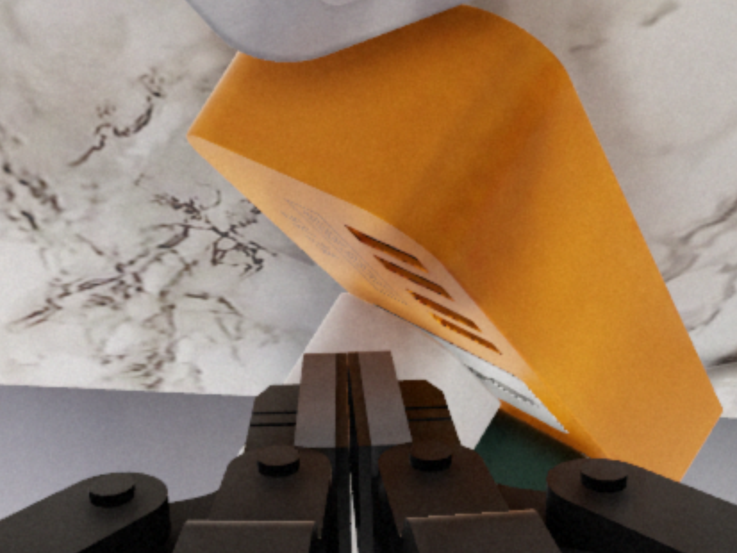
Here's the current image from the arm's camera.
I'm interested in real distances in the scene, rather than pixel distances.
d(point (124,543), point (113,36)) - 9 centimeters.
point (57,279) distance from point (325,405) - 13 centimeters.
point (57,279) observed depth - 24 centimeters.
camera range to point (709,423) - 24 centimeters.
point (124,543) depth - 10 centimeters.
true distance point (709,423) to point (227,430) - 19 centimeters.
viewer distance to point (227,430) - 38 centimeters.
